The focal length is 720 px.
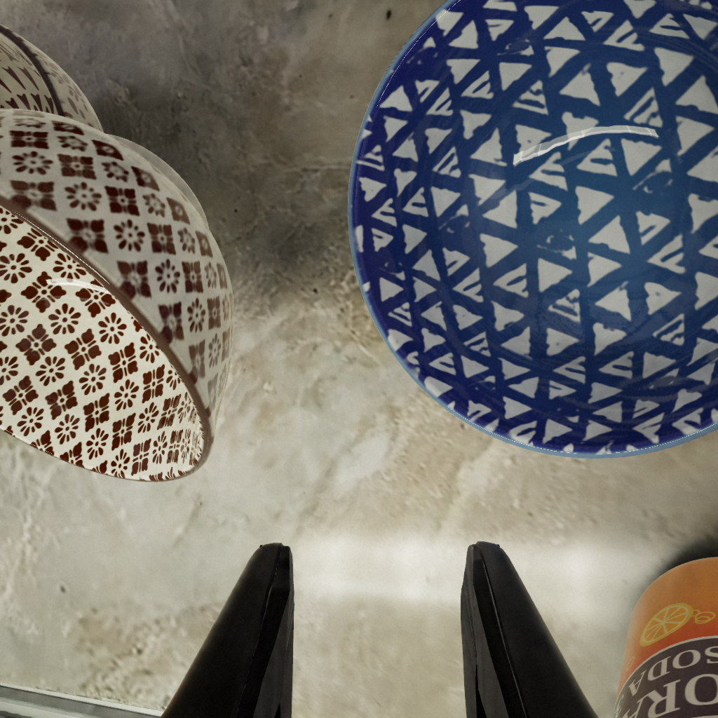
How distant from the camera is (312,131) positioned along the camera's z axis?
275 millimetres

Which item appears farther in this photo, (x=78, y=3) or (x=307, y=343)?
(x=78, y=3)

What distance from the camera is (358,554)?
0.290 metres

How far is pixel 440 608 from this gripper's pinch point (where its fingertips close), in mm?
187

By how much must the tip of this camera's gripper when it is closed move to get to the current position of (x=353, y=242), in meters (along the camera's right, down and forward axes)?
(-0.004, -0.063, 0.090)

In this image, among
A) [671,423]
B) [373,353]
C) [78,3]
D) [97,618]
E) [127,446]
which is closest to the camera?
[671,423]

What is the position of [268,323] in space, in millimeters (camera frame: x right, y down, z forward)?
(-37, -14, 294)

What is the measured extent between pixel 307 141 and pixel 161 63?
0.077 meters

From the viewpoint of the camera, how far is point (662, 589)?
0.220 meters

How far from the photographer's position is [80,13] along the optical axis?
31.5 centimetres

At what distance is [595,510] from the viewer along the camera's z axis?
249 millimetres

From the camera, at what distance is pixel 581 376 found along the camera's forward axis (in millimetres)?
202

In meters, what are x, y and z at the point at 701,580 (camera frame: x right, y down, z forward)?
(0.100, 0.065, 0.210)

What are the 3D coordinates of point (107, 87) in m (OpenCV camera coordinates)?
(-0.109, -0.118, 0.314)

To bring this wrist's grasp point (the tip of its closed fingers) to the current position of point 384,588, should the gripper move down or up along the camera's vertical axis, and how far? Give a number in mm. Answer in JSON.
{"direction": "down", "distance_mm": 59}

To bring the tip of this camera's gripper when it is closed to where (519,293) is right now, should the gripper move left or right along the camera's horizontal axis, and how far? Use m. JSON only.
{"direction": "right", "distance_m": 0.046}

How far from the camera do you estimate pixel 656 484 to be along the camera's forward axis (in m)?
0.239

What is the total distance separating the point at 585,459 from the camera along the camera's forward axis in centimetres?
24.8

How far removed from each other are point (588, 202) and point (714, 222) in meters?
0.034

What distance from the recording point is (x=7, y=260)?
0.750 feet

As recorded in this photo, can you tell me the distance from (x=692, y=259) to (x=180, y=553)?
0.247 metres

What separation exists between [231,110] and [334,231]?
6.7 cm

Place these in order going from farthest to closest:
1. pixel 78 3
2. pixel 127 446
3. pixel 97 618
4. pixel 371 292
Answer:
pixel 97 618, pixel 78 3, pixel 127 446, pixel 371 292

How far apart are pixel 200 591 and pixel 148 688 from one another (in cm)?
6.6

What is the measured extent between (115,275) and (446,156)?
0.345ft

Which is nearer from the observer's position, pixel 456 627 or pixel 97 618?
pixel 456 627

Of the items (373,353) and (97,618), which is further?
(97,618)
